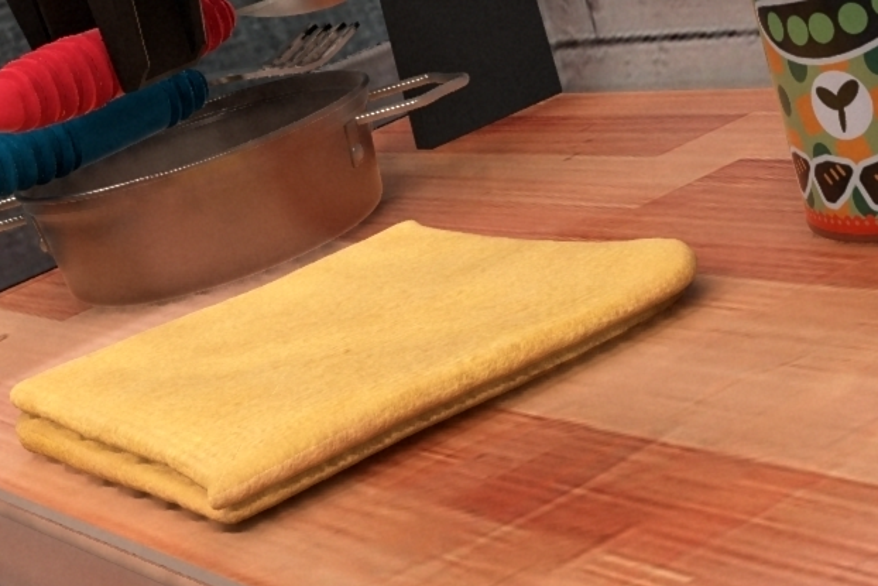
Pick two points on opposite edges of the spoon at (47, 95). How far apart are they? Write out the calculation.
True span ≈ 1.8 cm
Opposite edges: (29, 53), (58, 122)
Span in the image = sqrt((58 - 29)^2 + (122 - 53)^2) = 75 px
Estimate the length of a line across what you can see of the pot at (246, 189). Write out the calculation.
True span ≈ 12.1 cm
Opposite edges: (59, 268), (468, 77)
Span in the image = sqrt((468 - 59)^2 + (268 - 77)^2) = 451 px
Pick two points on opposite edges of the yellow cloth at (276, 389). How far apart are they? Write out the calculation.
True span ≈ 12.4 cm
Opposite edges: (81, 471), (640, 238)
Span in the image = sqrt((640 - 81)^2 + (471 - 238)^2) = 606 px
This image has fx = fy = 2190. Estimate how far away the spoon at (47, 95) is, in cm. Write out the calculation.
Distance from the camera = focal length * true span / span in the image = 2190 * 1.8 / 75 = 52.6 cm
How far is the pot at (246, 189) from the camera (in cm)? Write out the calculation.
Distance from the camera = focal length * true span / span in the image = 2190 * 12.1 / 451 = 58.8 cm
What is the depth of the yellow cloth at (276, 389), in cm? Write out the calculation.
Distance from the camera = focal length * true span / span in the image = 2190 * 12.4 / 606 = 44.8 cm
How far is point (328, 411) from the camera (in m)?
0.40
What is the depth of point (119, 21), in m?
0.54
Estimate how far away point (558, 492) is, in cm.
35.8
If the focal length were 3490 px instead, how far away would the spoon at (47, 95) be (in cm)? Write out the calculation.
Distance from the camera = focal length * true span / span in the image = 3490 * 1.8 / 75 = 83.8 cm
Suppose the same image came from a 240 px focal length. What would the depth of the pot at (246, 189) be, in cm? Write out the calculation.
Distance from the camera = focal length * true span / span in the image = 240 * 12.1 / 451 = 6.4 cm
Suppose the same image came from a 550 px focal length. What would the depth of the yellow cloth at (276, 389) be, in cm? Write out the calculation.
Distance from the camera = focal length * true span / span in the image = 550 * 12.4 / 606 = 11.3 cm
